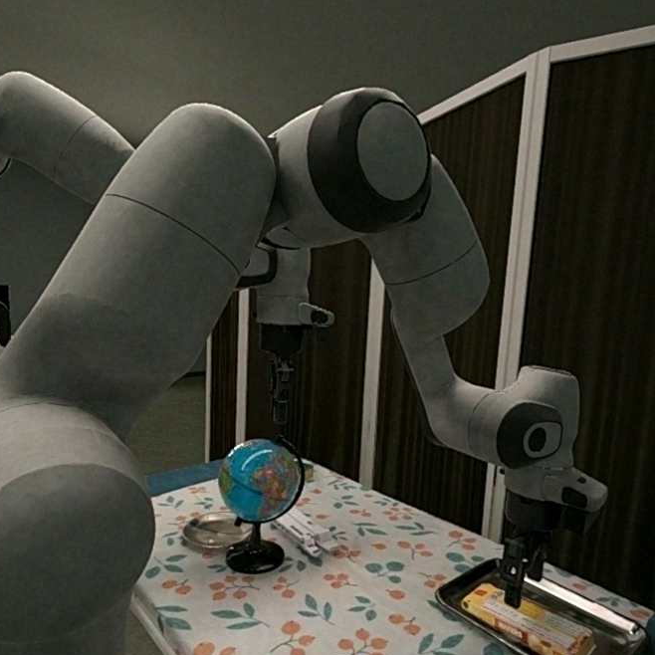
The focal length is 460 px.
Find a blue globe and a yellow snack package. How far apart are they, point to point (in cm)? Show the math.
Blue globe: pixel (265, 484), depth ≈ 76.4 cm
Yellow snack package: pixel (562, 646), depth ≈ 62.7 cm
Gap across the image ≈ 46.5 cm
Depth gap = 76.4 − 62.7 = 13.7 cm
Straight-line distance = √(gap across the image² + depth gap²) = √(46.5² + 13.7²) = 48.5 cm
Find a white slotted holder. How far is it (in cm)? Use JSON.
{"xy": [296, 522], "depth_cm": 95.7}
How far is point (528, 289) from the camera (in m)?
1.016
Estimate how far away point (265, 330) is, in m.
0.777
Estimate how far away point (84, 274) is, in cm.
29.0
